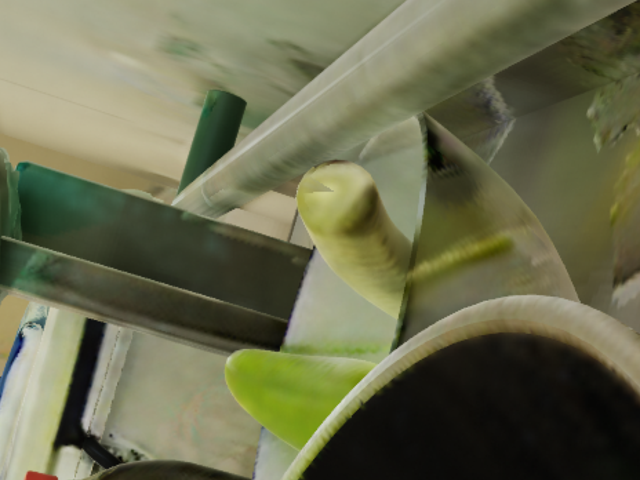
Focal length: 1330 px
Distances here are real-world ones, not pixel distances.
I'm wondering how far point [328, 477] is from point [477, 437]. Tell me briefly.
It comes to 2.2 inches.

Find which of point [328, 477] and point [570, 29] lies farther from the camera. Tell me briefly.
Point [328, 477] lies farther out.

Is point [193, 428] at less than 10 inches from the camera? Answer yes or no.
No

What's the 3D distance point [235, 313] to point [513, 117]? Tell me briefly.
That's roughly 5.7 inches.

Estimate depth: point [377, 80]. Tell me briefly.
Around 11.4 inches.

In three-dimensional space, how far apart are point [570, 29] and point [377, 80]? Tell me briefly.
approx 3.3 inches

